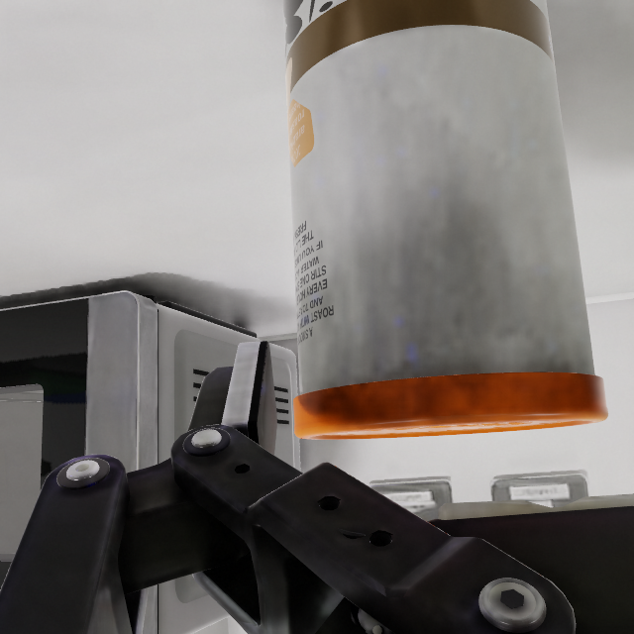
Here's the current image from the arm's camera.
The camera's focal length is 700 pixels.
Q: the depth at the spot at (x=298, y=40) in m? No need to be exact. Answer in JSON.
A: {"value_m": 0.18}
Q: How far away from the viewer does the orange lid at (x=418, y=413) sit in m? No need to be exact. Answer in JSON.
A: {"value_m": 0.14}
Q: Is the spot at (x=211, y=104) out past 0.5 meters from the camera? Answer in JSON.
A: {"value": false}
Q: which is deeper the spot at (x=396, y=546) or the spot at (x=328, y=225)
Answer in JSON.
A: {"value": "spot at (x=328, y=225)"}
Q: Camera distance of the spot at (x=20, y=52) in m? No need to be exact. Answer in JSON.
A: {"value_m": 0.23}
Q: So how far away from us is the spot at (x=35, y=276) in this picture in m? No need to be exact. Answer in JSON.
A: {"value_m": 0.50}
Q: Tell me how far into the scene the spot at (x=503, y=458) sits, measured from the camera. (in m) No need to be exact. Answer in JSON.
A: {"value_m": 0.67}
